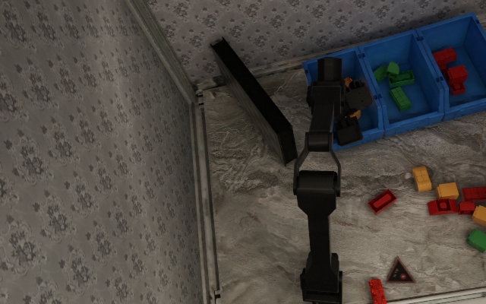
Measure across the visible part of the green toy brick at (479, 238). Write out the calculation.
True size ≈ 4.2 cm
Opposite edges: (473, 248), (483, 232)
Size in the image = √((483 − 473)² + (248 − 232)²) = 19 px
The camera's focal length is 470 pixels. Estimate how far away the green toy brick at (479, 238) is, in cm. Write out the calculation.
Distance from the camera = focal length × true size / size in the image = 470 × 4.2 / 19 = 103.9 cm
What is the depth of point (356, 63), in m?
1.262
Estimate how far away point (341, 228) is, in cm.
116.3
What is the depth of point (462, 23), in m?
1.224
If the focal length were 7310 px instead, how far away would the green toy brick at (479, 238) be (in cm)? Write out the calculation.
Distance from the camera = focal length × true size / size in the image = 7310 × 4.2 / 19 = 1615.9 cm
